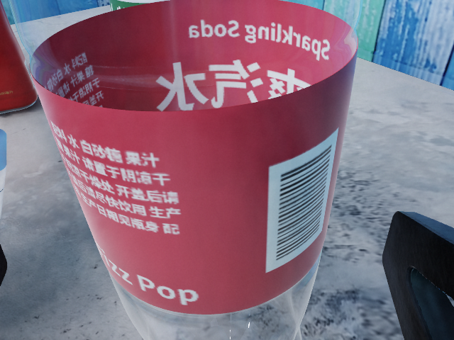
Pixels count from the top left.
The distance from the fingertips to point (335,275) is 0.163m.
The distance from the fingertips to point (343,249) is 0.177m.
The distance from the fingertips to point (368,304) is 0.160m.
